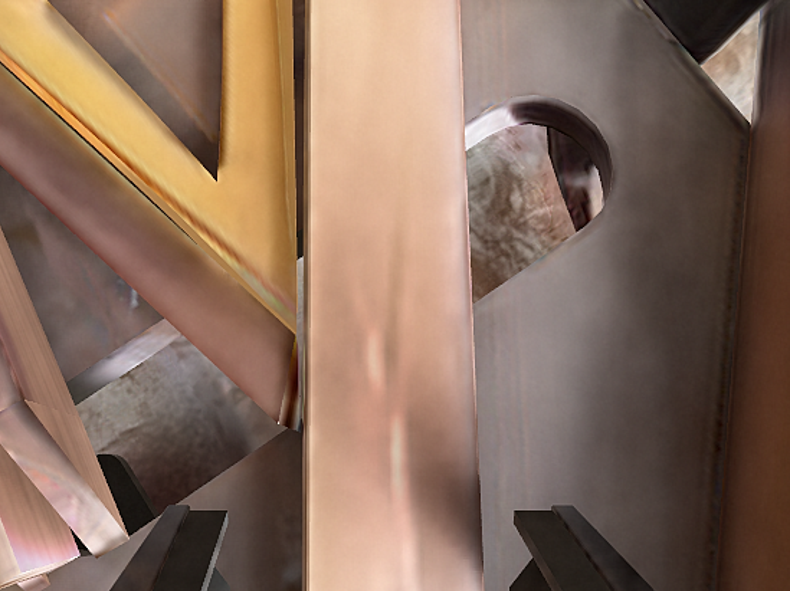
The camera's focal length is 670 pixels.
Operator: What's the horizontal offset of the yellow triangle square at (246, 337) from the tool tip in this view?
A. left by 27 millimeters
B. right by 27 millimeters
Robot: A
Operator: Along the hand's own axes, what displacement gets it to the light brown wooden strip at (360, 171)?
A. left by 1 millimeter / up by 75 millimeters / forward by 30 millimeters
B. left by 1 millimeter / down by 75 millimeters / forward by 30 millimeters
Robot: A
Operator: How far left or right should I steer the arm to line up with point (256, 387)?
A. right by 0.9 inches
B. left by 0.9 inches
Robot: B
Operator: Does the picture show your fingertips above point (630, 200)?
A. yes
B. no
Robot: B
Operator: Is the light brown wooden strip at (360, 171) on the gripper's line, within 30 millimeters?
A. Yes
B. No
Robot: B
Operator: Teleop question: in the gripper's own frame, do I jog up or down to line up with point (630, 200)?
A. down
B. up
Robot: B
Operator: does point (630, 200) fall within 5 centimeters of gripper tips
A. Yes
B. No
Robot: B
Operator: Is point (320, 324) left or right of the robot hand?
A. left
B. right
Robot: A
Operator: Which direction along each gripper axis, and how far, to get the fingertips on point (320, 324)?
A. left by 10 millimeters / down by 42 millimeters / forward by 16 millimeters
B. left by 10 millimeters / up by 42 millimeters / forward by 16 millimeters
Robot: B
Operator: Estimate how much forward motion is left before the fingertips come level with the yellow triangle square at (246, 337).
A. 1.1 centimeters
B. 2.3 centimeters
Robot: B
